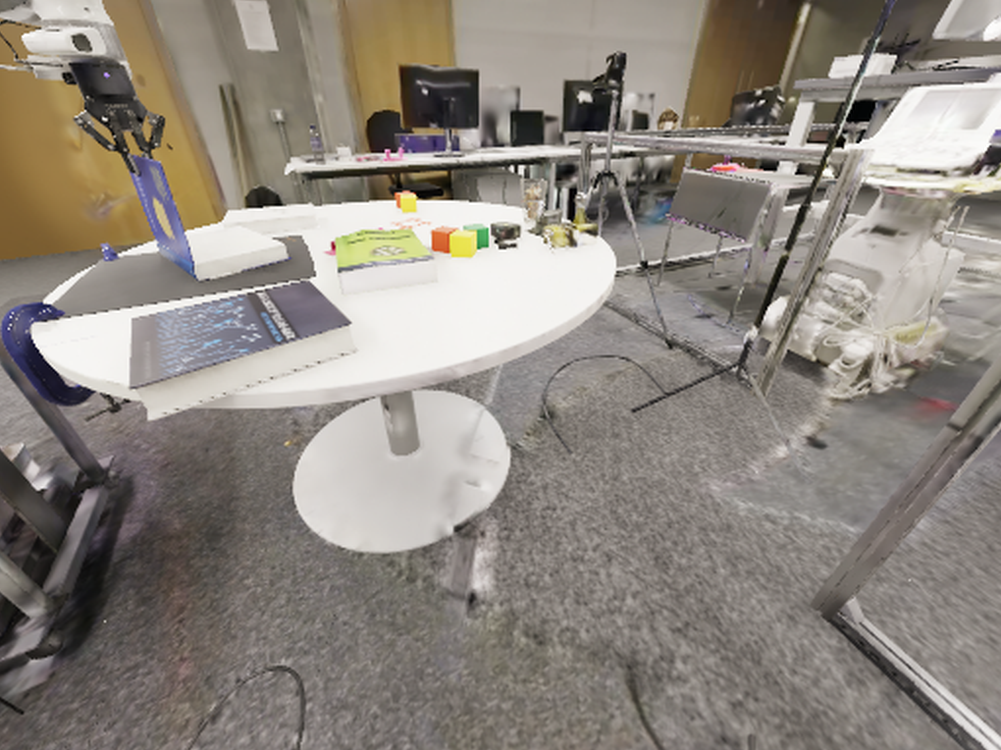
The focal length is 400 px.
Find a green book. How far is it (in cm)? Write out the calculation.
Position in the image: (383, 262)
Opposite edges: (338, 264), (429, 251)
Size in pixels = √((429 − 338)² + (264 − 251)²) = 92 px
Real size ≈ 17.6 cm
Distance = focal length × real size / size in pixels = 400 × 17.6 / 92 = 76.5 cm
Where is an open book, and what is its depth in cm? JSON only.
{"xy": [214, 248], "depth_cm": 85.2}
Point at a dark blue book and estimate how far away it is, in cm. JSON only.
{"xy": [267, 336], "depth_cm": 49.7}
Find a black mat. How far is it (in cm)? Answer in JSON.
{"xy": [97, 295], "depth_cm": 73.2}
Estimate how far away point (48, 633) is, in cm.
85.6
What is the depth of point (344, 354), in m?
0.54
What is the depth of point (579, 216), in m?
0.96
